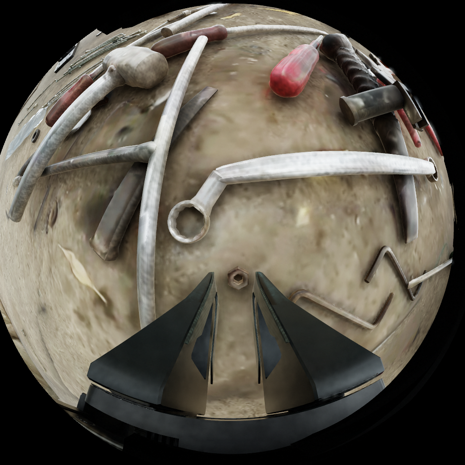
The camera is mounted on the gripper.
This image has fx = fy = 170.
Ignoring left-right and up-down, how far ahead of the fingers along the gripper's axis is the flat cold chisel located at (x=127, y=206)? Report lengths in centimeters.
I'd say 2.2 centimeters.
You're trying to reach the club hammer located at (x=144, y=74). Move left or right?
Pretty sure it's left.
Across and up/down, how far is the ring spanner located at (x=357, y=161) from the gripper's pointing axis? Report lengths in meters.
Shift 0.081 meters to the right and 0.074 meters up.
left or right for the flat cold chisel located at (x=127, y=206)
The answer is left.
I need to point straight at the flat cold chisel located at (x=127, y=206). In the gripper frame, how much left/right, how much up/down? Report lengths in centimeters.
Aligning the claw with the flat cold chisel located at (x=127, y=206) in the gripper's frame takes 7.1 centimeters to the left and 4.2 centimeters up.
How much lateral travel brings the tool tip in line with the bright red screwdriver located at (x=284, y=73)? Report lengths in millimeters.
From here, 36 millimeters to the right.
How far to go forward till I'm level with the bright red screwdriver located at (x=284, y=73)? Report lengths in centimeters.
About 4.6 centimeters along the axis.
